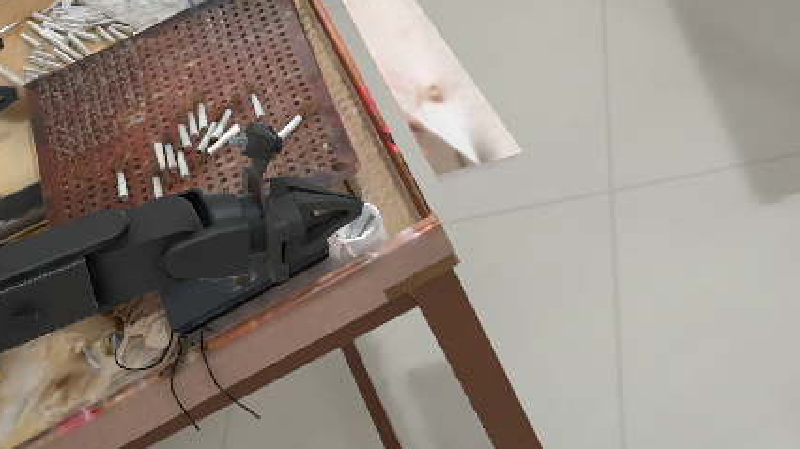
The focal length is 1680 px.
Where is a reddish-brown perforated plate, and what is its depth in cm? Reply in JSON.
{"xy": [220, 38], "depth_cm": 189.3}
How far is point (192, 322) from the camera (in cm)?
161.4
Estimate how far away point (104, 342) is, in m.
1.696
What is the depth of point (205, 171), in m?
1.738
